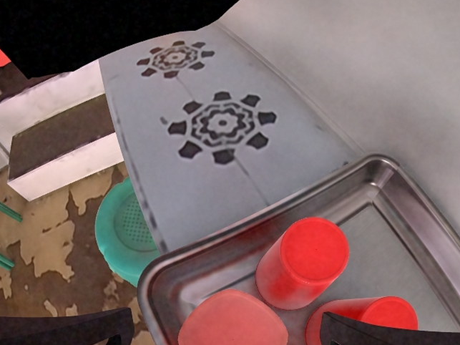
Q: Where's the spot at x=360, y=291 relative to the claw, left or right?
A: For the spot at x=360, y=291, it's right.
Q: Give the sideways, vertical and forward/back distances from the fingertips to the spot at x=353, y=185.
A: Roughly 5.9in to the right, 1.5in up and 8.4in forward.
Q: The gripper must shift which way to line up with the spot at x=257, y=154, left or right?
A: Pretty sure it's right.
Q: Say whether I should move up or down, in my camera's view, to point at the spot at x=257, y=154.
A: Up in the wrist-cam view.
Q: What distance separates the spot at x=360, y=291 from the camera?
A: About 9.2in from the camera.
